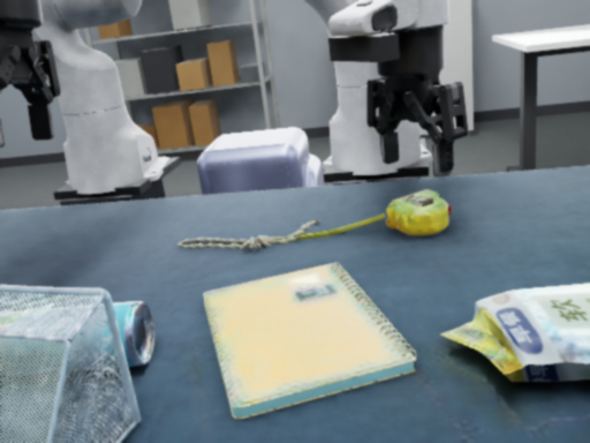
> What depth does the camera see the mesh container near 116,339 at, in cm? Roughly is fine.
41 cm.
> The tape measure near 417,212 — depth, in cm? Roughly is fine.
70 cm.
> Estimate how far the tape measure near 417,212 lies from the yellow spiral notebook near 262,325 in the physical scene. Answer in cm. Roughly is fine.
26 cm.
